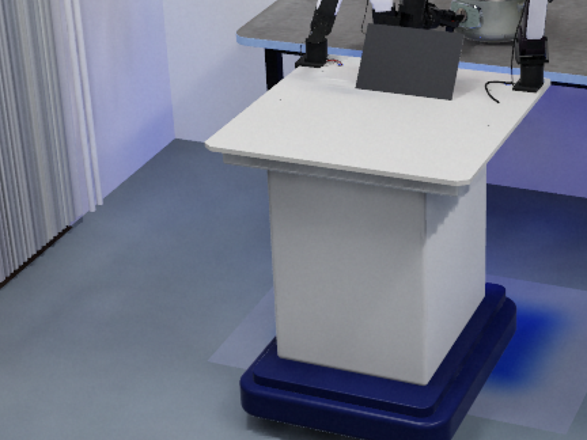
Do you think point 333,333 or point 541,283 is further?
point 541,283

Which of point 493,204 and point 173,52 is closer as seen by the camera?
point 493,204

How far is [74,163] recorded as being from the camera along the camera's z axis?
199.52 inches

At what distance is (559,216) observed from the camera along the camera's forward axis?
16.550 feet

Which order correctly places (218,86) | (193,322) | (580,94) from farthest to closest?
(218,86), (580,94), (193,322)

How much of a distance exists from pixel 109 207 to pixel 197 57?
0.660m

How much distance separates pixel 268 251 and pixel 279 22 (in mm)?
758

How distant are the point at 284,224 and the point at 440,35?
64.4cm

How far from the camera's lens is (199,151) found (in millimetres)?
5629

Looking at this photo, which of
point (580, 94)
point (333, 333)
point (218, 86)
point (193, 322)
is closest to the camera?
point (333, 333)

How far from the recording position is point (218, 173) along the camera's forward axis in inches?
214.96

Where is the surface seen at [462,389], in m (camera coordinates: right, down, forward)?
(0.425, 0.425, 3.958)

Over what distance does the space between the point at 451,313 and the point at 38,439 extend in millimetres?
1121

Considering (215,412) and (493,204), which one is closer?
(215,412)

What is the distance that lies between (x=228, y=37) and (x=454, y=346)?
179.4cm

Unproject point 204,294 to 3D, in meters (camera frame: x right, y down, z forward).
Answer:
(-0.267, 0.222, 4.716)

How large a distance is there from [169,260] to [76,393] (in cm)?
76.0

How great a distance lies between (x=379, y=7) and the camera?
164.49 inches

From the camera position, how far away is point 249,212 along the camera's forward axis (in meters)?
5.180

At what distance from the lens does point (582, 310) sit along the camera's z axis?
452.4 centimetres

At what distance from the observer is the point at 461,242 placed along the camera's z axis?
4.010m

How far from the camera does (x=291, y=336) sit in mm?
4014

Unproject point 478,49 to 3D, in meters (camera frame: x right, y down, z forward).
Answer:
(0.510, -0.469, 4.325)
